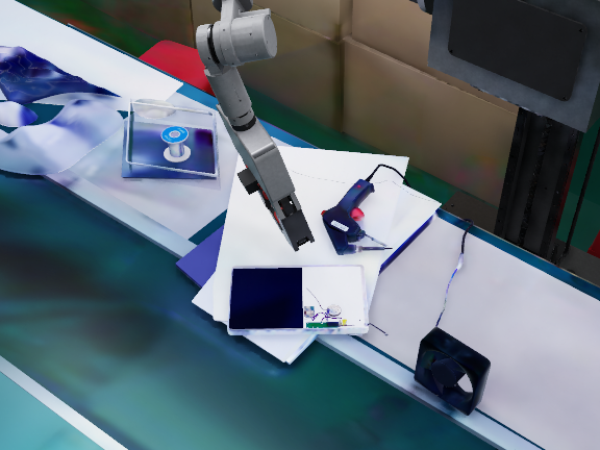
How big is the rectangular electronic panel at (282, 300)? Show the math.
True size ≈ 24.8 cm
Edges: (229, 300), (366, 300)
Apparent size = 366 - 229 = 137 px
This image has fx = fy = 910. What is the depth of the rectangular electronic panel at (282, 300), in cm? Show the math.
Distance from the camera = focal length · true size / apparent size = 910 · 24.8 / 137 = 164.7 cm
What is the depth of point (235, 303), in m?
1.63
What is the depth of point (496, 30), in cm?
151.2
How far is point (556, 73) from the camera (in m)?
1.49
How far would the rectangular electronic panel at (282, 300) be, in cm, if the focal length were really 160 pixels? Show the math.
Distance from the camera = focal length · true size / apparent size = 160 · 24.8 / 137 = 29.0 cm
